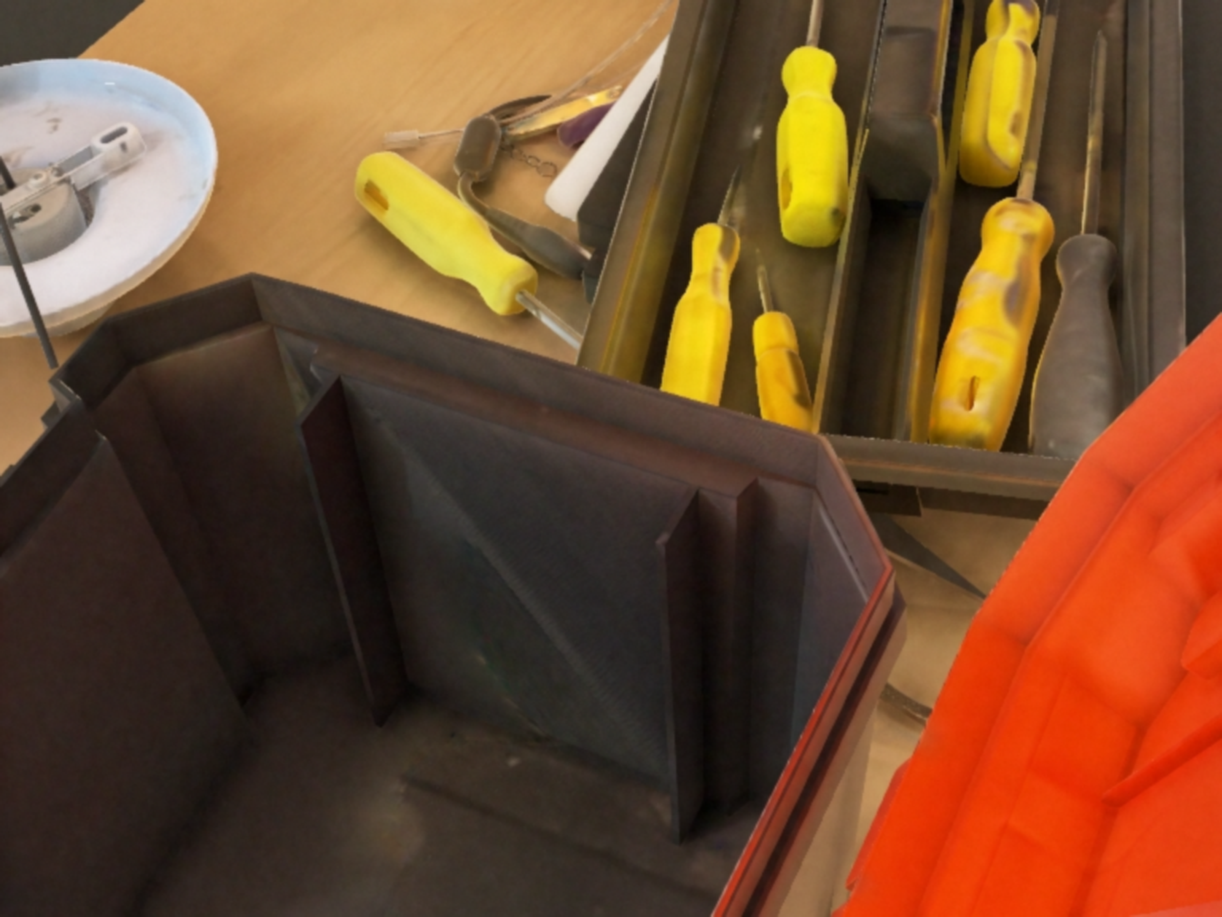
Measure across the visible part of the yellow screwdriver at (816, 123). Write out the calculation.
Real size ≈ 2.3 cm
Opposite edges: (778, 123), (844, 123)
Size in pixels = 844 − 778 = 66 px
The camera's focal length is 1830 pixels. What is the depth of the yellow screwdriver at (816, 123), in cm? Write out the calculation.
Depth = focal length × real size ÷ size in pixels = 1830 × 2.3 ÷ 66 = 63.8 cm
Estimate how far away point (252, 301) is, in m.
0.464
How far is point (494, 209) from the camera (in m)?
0.666
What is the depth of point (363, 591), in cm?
50.0
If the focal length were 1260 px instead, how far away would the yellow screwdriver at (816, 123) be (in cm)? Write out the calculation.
Depth = focal length × real size ÷ size in pixels = 1260 × 2.3 ÷ 66 = 43.9 cm
